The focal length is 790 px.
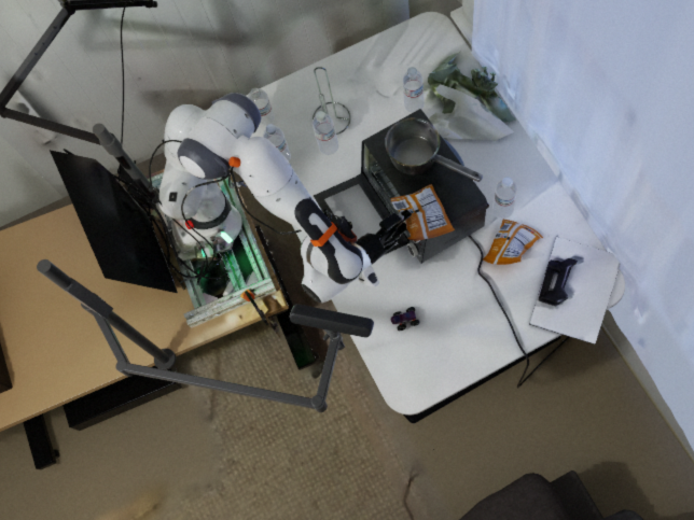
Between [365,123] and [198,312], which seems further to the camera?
[365,123]

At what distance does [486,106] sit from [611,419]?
125.0 cm

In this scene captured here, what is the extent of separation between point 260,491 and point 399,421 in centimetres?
56.5

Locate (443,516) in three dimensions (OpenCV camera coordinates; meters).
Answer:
(0.345, 0.919, 2.797)

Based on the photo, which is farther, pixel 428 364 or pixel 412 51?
pixel 412 51

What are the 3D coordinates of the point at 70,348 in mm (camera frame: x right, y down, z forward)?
(-809, 261, 2391)

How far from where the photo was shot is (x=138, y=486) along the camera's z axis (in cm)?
294.8

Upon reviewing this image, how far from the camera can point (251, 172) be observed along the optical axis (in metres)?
1.779

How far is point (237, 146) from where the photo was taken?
1786 millimetres

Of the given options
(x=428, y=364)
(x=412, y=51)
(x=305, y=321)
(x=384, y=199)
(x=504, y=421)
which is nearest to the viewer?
(x=305, y=321)

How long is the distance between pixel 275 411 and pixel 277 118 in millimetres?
1100

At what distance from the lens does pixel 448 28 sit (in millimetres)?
2681

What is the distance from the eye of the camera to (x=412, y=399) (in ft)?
7.306

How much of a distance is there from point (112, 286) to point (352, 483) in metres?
1.115

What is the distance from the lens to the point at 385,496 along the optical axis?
284.3 centimetres

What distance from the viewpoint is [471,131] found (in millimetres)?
2497

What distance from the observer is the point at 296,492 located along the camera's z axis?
2878mm
